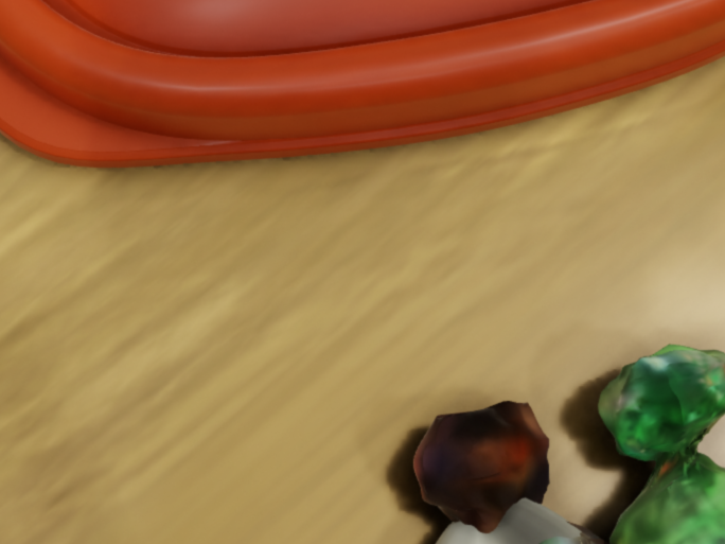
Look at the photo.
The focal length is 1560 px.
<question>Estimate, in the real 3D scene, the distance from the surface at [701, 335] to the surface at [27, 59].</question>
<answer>78mm</answer>
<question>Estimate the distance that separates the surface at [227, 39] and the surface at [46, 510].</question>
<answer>54mm</answer>
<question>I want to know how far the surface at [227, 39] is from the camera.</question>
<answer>170mm</answer>
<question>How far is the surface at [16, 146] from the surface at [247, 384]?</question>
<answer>37mm</answer>
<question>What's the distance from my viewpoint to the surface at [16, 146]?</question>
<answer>174mm</answer>
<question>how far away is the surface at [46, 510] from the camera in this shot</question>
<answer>165mm</answer>
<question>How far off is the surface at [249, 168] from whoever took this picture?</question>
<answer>174mm</answer>
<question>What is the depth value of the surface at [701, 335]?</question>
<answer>170mm</answer>
